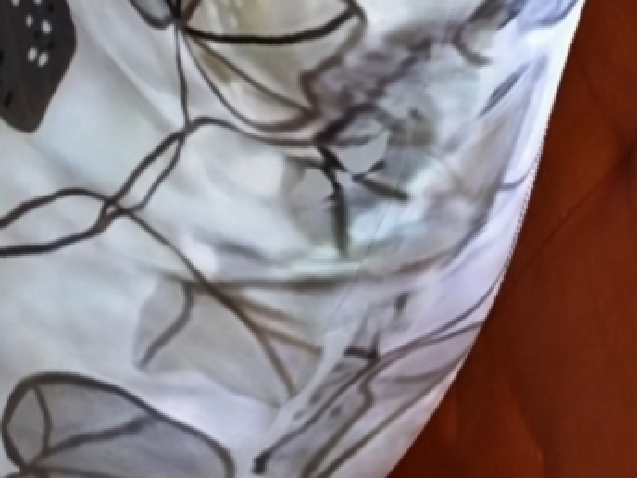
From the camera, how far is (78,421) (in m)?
1.34

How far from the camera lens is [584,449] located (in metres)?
1.37

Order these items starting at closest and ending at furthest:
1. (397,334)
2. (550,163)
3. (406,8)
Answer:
(406,8), (397,334), (550,163)

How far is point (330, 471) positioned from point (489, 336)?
11.4 cm

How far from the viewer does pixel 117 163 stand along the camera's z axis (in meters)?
1.31

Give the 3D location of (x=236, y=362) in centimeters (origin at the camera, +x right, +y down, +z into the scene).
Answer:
(-2.4, 3.6, 131.3)

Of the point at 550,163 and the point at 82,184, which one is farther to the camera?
the point at 550,163

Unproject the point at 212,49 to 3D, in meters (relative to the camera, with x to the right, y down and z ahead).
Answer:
(-0.030, -0.054, 1.264)

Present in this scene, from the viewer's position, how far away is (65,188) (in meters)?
1.33

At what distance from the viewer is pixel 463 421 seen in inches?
56.94

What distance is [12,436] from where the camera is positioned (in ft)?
4.46

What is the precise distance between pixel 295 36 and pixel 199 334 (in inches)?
4.65

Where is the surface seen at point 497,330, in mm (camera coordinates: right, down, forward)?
(58, 30, 1438)

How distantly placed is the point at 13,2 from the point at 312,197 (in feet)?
0.45

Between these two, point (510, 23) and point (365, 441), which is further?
point (365, 441)

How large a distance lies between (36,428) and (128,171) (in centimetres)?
9.5

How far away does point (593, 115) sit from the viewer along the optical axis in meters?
1.43

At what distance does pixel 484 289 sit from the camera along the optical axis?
1.32 m

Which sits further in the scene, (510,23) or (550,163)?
(550,163)

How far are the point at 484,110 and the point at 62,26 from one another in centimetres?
14.9

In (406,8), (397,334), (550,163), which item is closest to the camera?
(406,8)

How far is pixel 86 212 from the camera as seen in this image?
1.32 meters

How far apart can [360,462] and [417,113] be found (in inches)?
5.90
